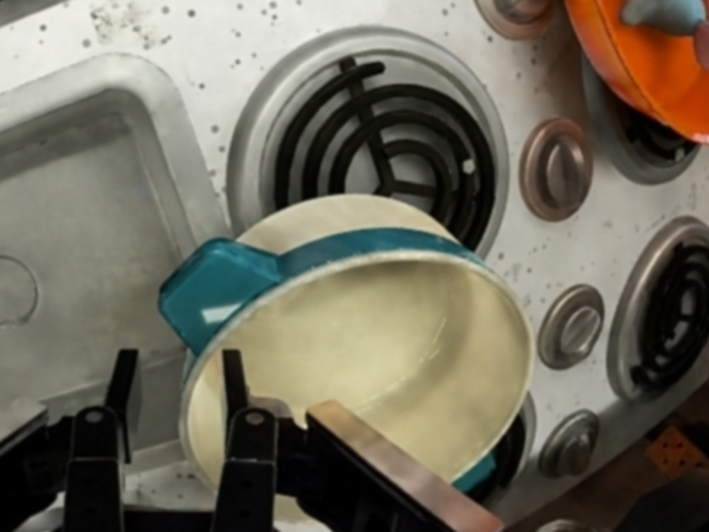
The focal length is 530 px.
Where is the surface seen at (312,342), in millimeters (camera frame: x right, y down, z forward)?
(-17, 33, 223)

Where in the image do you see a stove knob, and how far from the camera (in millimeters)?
(519, 2), 218 millimeters

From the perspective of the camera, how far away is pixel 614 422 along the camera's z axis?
0.356 metres

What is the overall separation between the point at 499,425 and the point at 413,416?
0.050 meters

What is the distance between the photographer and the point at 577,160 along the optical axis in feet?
0.811

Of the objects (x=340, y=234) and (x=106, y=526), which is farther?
(x=340, y=234)

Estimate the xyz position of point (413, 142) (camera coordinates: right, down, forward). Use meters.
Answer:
(0.025, -0.049, 0.213)

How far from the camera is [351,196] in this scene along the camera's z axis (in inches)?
7.35

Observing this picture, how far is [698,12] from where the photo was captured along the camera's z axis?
214 millimetres

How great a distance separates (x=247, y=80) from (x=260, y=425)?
13.5cm

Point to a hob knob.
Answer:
[558, 174]

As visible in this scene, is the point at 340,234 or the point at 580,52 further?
the point at 580,52

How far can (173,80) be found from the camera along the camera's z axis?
0.187m

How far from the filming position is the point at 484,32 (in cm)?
23.2

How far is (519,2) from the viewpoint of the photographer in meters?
0.218

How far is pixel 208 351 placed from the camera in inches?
5.68

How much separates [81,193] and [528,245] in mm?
236

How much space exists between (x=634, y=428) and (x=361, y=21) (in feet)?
1.177

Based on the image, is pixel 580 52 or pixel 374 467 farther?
pixel 580 52
